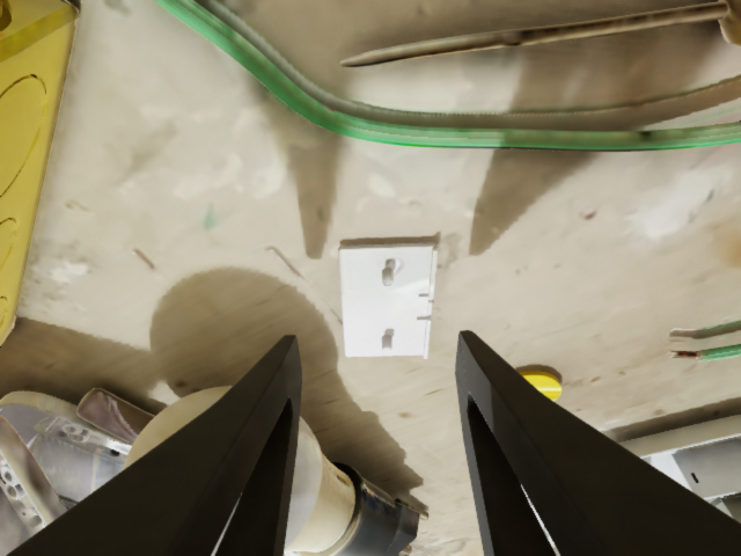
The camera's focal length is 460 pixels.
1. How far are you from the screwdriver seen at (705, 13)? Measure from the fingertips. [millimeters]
91 mm
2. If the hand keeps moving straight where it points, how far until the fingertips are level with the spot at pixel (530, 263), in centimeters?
2.1 cm
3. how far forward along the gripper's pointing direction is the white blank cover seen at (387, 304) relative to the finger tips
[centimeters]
2.0 cm
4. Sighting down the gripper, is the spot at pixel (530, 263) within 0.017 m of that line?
no
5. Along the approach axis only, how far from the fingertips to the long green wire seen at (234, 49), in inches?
0.5 in
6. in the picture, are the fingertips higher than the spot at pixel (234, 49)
no
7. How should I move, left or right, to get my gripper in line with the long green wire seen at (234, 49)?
left
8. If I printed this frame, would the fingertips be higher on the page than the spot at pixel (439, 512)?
yes
